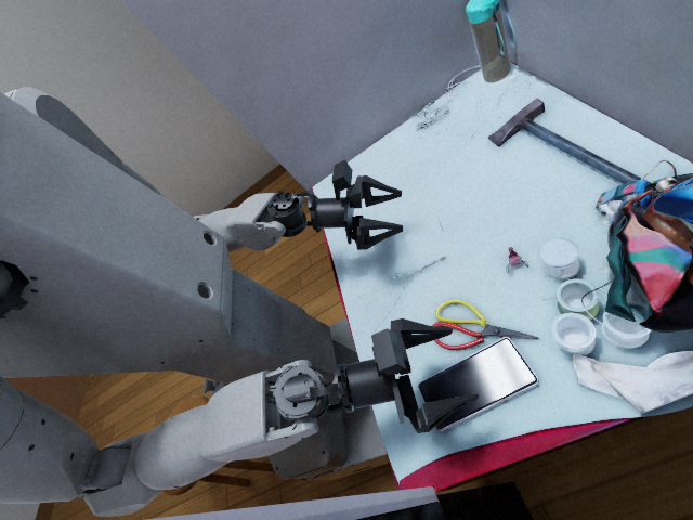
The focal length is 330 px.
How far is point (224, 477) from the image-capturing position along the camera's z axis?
1.359m

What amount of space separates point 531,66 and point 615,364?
2.125 feet

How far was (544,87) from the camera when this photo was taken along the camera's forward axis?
0.707 m

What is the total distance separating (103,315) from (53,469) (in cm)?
21.0

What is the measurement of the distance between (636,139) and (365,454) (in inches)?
41.11

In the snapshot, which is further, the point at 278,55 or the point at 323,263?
the point at 323,263

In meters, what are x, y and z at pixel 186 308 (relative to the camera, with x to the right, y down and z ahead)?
(-0.247, 0.074, 0.503)

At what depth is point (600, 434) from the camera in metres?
0.946

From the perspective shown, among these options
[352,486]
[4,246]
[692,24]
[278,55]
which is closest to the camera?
[4,246]

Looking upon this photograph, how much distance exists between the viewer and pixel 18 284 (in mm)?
395

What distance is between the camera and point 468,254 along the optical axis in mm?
617

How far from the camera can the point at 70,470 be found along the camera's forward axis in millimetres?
487

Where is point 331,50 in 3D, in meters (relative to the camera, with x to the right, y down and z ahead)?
(-0.033, -0.473, 0.736)

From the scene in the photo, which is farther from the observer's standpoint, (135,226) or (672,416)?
(672,416)

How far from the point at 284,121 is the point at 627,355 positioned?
81.6 cm

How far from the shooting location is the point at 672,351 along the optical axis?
408 mm

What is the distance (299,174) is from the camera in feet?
3.122

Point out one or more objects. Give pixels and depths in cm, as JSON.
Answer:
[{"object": "water bottle", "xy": [498, 69], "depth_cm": 76.4}, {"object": "crumpled multicolour fabric", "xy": [640, 243], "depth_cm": 36.3}, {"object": "crumpled white cloth", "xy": [674, 381], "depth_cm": 38.1}]
